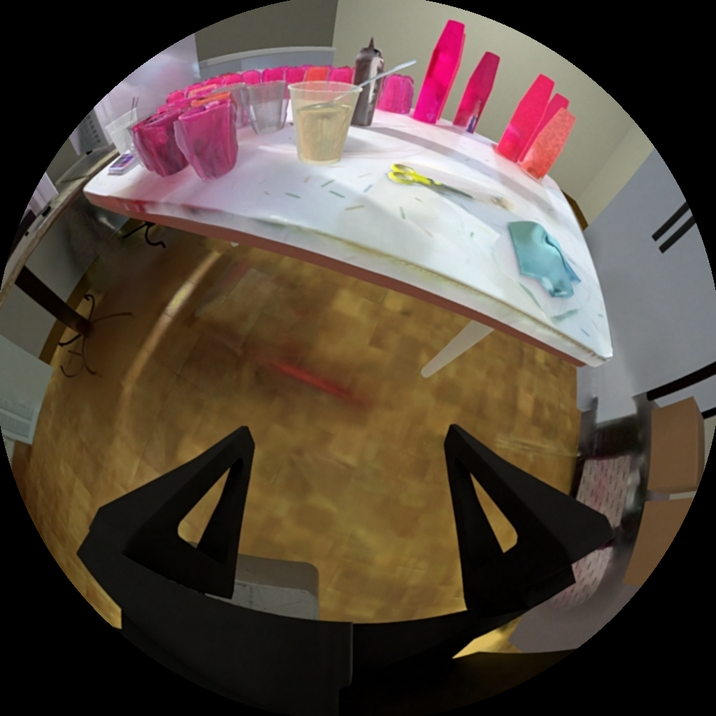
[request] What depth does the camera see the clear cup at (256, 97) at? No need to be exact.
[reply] 24 cm
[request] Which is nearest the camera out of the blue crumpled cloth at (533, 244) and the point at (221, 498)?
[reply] the point at (221, 498)
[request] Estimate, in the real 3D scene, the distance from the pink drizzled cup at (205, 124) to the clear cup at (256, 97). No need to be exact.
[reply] 18 cm
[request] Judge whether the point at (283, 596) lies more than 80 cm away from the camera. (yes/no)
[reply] no
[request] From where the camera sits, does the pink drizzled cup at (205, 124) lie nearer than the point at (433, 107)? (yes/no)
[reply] yes
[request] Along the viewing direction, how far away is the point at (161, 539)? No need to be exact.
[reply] 4 cm
